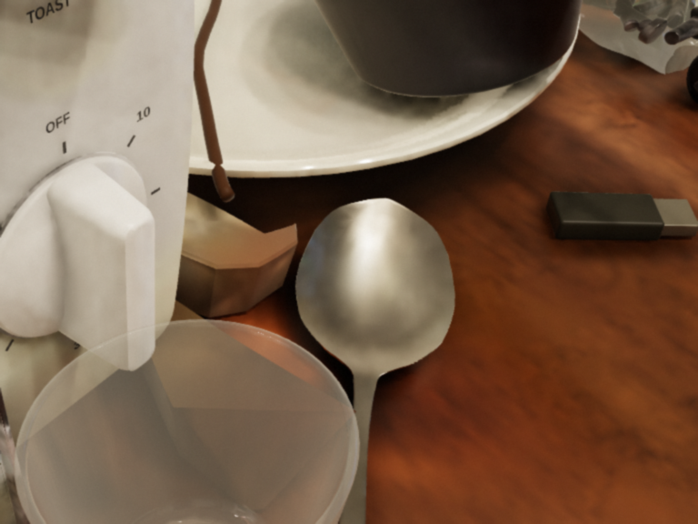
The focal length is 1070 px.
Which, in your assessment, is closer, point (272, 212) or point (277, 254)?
point (277, 254)

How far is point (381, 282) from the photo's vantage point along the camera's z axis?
0.281 meters

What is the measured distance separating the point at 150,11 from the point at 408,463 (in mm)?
119

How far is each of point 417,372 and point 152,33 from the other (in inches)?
4.59

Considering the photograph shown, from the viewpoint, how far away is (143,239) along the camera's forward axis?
0.581ft

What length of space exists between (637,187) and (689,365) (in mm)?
72

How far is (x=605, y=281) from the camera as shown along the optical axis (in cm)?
29.6

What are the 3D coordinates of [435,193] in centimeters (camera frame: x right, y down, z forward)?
(2.6, -2.0, 31.6)

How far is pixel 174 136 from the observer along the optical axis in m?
0.204

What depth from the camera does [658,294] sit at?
294 millimetres

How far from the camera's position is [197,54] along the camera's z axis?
31.8cm

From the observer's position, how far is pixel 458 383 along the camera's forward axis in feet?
0.865

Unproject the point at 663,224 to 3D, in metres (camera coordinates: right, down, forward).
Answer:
(0.090, -0.011, 0.306)

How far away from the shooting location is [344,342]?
26.6 cm

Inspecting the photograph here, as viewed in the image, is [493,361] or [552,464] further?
[493,361]

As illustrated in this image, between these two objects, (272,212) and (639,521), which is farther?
(272,212)

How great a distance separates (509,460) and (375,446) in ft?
0.102
